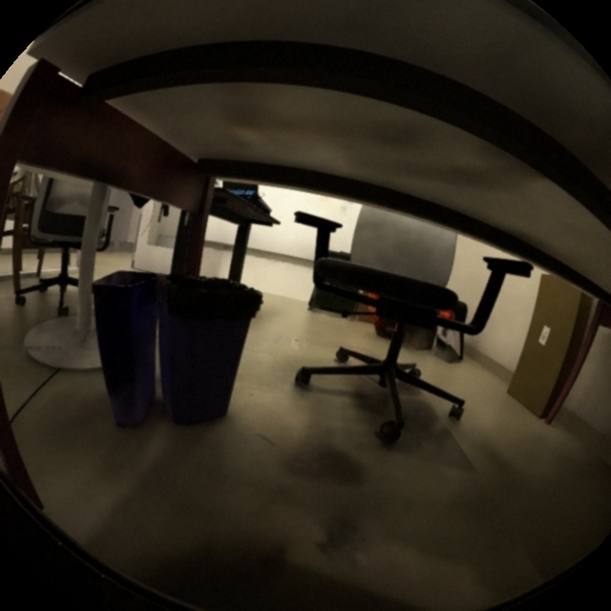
viewer distance to the grey office chair at [65, 205]: 92 cm
depth to the desk chair at [405, 243]: 109 cm
farther from lens, pixel [89, 481] or the blue bin at [129, 384]: The blue bin at [129, 384]
